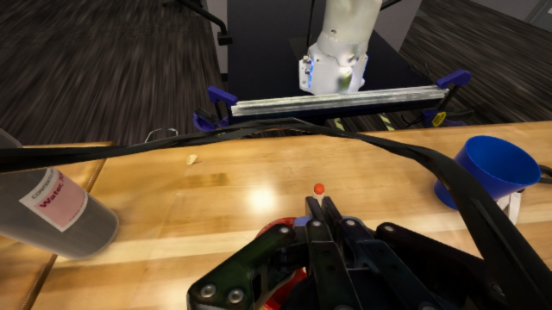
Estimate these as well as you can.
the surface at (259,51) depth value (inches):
29
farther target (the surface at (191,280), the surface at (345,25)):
surface at (345,25)
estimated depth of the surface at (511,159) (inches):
12
